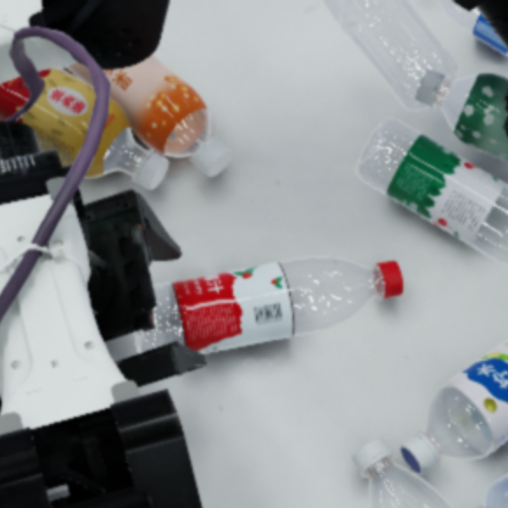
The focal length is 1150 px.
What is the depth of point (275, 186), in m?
1.048
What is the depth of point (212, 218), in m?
1.025
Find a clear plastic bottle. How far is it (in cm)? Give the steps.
Position in the image: (486, 198)
Endpoints: (452, 234), (489, 173)
Span in the image = sqrt((489 - 452)^2 + (234 - 173)^2) = 71 px
Physical span: about 6.2 cm
Depth = focal length * physical span / span in the image = 1150 * 6.2 / 71 = 100.4 cm
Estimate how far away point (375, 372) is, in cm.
99.2
